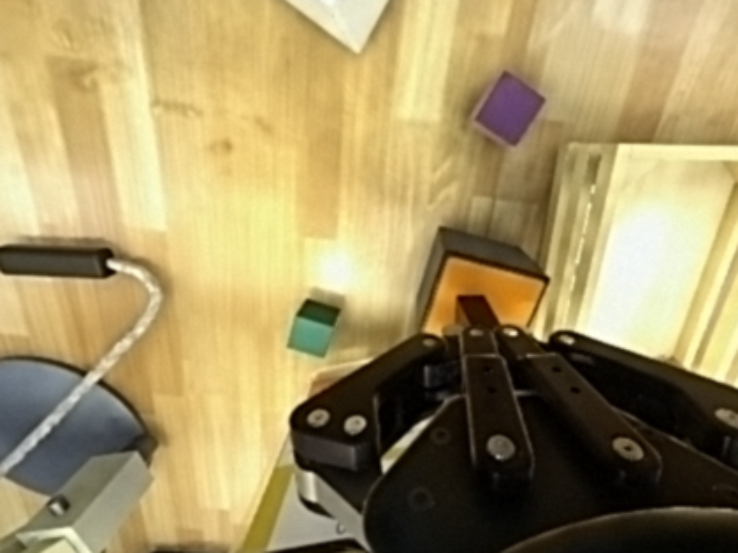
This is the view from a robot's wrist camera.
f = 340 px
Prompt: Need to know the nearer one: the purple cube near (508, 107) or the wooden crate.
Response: the purple cube

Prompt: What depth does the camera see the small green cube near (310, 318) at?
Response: 21.0 centimetres

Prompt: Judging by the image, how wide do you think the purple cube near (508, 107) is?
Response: 2.8 centimetres

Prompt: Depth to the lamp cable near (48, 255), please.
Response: 20.7 centimetres

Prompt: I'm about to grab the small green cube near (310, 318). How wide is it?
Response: 2.5 centimetres

